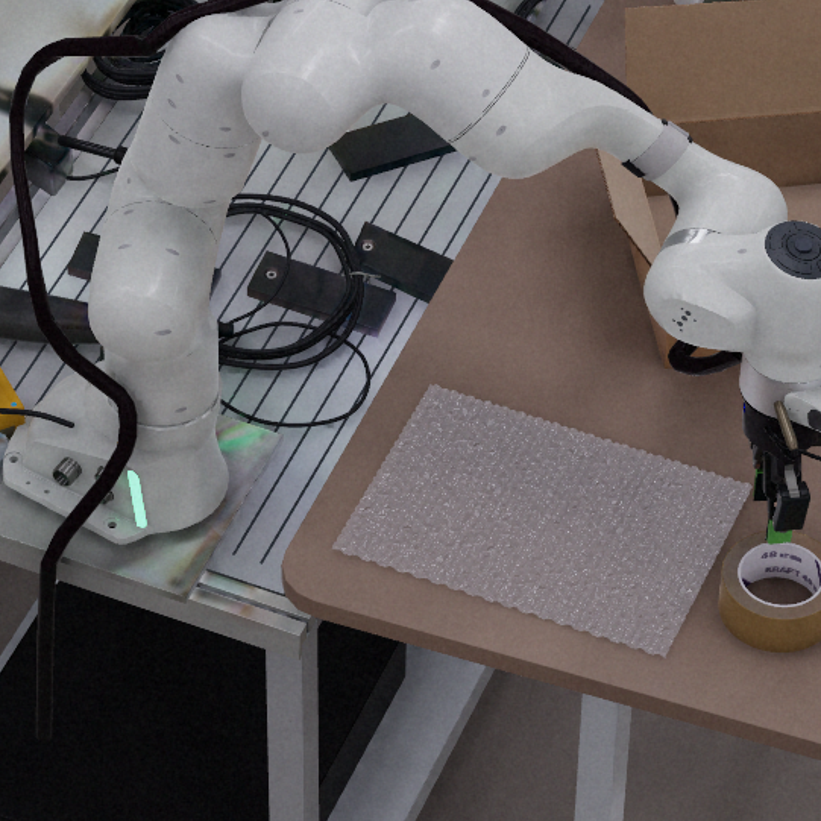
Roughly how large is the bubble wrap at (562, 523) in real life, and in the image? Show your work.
True span ≈ 33.9 cm
Edges: (381, 465), (708, 571)
Span in pixels = √((708 - 381)² + (571 - 465)²) = 344 px
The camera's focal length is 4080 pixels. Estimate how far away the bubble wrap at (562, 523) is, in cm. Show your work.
Distance from the camera = focal length · true span / span in pixels = 4080 · 33.9 / 344 = 402.1 cm
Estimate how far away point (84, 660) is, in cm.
465.2
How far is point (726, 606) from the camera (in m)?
3.828
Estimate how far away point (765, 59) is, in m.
4.165
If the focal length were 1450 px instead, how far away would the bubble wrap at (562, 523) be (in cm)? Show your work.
Distance from the camera = focal length · true span / span in pixels = 1450 · 33.9 / 344 = 142.9 cm
